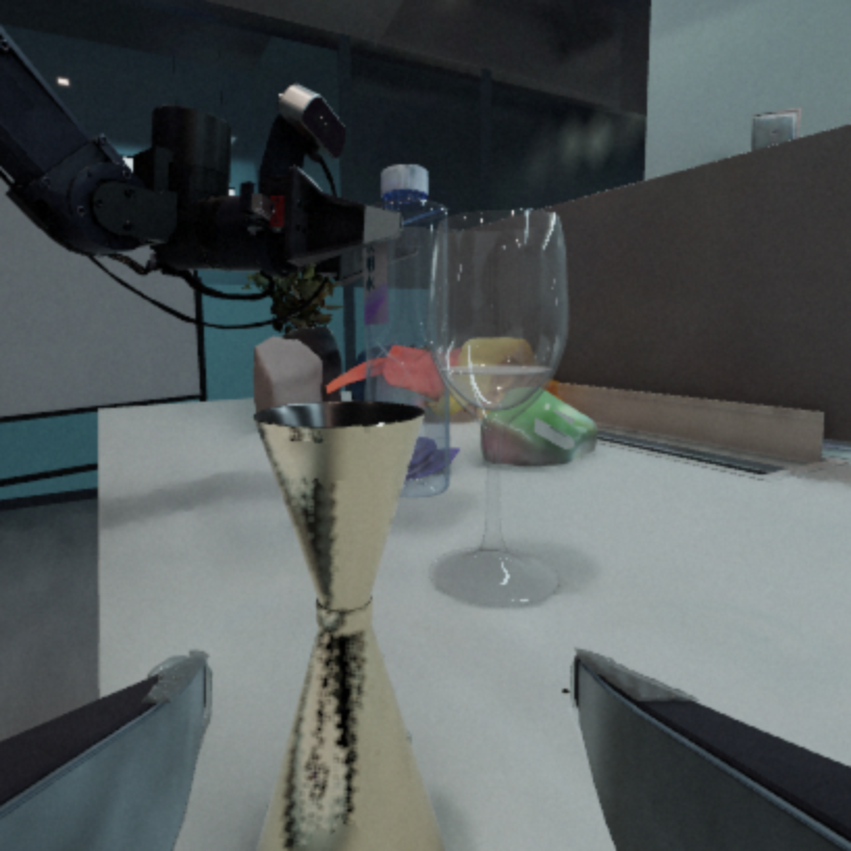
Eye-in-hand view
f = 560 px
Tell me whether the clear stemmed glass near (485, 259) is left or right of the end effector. right
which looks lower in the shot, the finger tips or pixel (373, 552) the finger tips
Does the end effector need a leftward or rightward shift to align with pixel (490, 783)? right
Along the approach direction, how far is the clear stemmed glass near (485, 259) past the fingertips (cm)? about 17.8 cm
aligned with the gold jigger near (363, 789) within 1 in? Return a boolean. false
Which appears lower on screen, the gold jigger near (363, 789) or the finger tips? the gold jigger near (363, 789)
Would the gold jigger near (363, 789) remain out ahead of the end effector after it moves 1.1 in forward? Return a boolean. true
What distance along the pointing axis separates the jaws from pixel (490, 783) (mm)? about 86 mm
